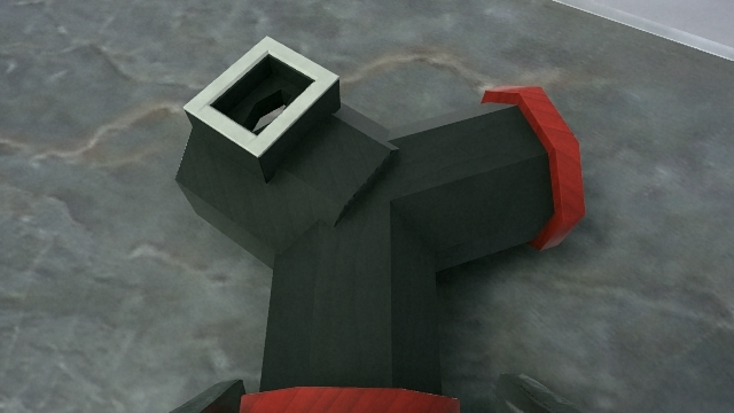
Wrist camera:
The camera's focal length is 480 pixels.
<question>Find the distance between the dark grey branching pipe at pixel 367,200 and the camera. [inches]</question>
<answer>4.7 in</answer>
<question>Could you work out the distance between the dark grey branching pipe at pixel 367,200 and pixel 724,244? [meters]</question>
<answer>0.129 m</answer>
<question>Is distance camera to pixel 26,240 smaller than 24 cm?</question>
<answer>Yes</answer>
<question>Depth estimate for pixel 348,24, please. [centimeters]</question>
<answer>21.4 cm</answer>
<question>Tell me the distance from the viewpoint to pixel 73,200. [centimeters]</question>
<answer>17.0 cm</answer>
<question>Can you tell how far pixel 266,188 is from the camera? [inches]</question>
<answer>4.7 in</answer>
